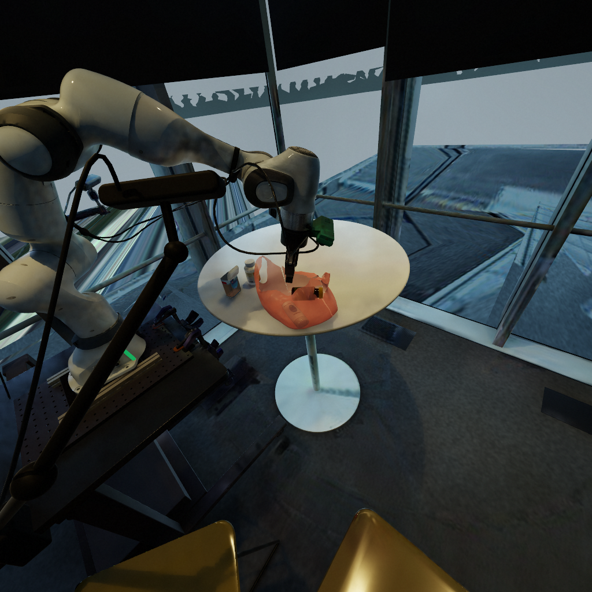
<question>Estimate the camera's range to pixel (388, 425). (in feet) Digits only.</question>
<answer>5.1</answer>
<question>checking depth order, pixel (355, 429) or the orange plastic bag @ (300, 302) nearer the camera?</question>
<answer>orange plastic bag @ (300, 302)</answer>
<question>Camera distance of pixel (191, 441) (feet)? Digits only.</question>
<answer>5.3</answer>
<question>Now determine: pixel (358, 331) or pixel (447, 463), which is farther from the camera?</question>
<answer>pixel (358, 331)</answer>
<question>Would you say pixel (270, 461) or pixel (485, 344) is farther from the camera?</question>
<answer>pixel (485, 344)</answer>
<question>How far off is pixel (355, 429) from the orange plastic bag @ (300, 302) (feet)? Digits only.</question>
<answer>3.9</answer>
